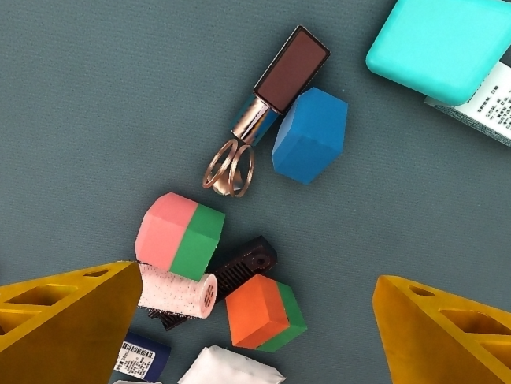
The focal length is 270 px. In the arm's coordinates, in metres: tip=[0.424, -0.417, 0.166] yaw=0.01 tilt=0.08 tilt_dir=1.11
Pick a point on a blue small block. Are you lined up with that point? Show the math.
Blue small block: at (316, 148)
Spot straight below the gripper: (256, 184)
Offset right in the image ≈ 0.025 m
Offset up in the image ≈ 0.036 m
Image right, in the arm's axes = (cos(yaw), sin(yaw)) = (cos(0.01), sin(0.01)) = (1.000, 0.010)
Image up, in the arm's axes = (-sin(yaw), cos(yaw)) = (-0.010, 1.000)
Move = offset right × image right + offset up × image up = 0.025 × (1.000, 0.010) + 0.036 × (-0.010, 1.000) = (0.025, 0.036) m
Goal = tip + move = (0.424, -0.417) + (0.025, 0.036) = (0.449, -0.381) m
Length of the move = √(0.025² + 0.036²) = 0.044 m
Lined up (within 0.02 m)? 0.044 ≥ 0.02, so no
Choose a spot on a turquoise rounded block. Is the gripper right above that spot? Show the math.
Turquoise rounded block: at (439, 47)
Spot straight below the gripper: (256, 184)
Offset right in the image ≈ 0.077 m
Offset up in the image ≈ 0.078 m
Image right, in the arm's axes = (cos(yaw), sin(yaw)) = (cos(0.01), sin(0.01)) = (1.000, 0.010)
Image up, in the arm's axes = (-sin(yaw), cos(yaw)) = (-0.010, 1.000)
Move = offset right × image right + offset up × image up = 0.077 × (1.000, 0.010) + 0.078 × (-0.010, 1.000) = (0.076, 0.079) m
Goal = tip + move = (0.424, -0.417) + (0.076, 0.079) = (0.500, -0.338) m
Length of the move = √(0.076² + 0.079²) = 0.110 m
Lined up (within 0.02 m)? 0.110 ≥ 0.02, so no
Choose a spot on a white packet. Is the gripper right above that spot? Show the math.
White packet: at (220, 382)
Spot straight below the gripper: (256, 184)
Offset right in the image ≈ -0.026 m
Offset up in the image ≈ -0.166 m
Image right, in the arm's axes = (cos(yaw), sin(yaw)) = (cos(0.01), sin(0.01)) = (1.000, 0.010)
Image up, in the arm's axes = (-sin(yaw), cos(yaw)) = (-0.010, 1.000)
Move = offset right × image right + offset up × image up = -0.026 × (1.000, 0.010) + (-0.166) × (-0.010, 1.000) = (-0.024, -0.166) m
Goal = tip + move = (0.424, -0.417) + (-0.024, -0.166) = (0.400, -0.583) m
Length of the move = √((-0.024)² + (-0.166)²) = 0.168 m
Lined up (within 0.02 m)? 0.168 ≥ 0.02, so no
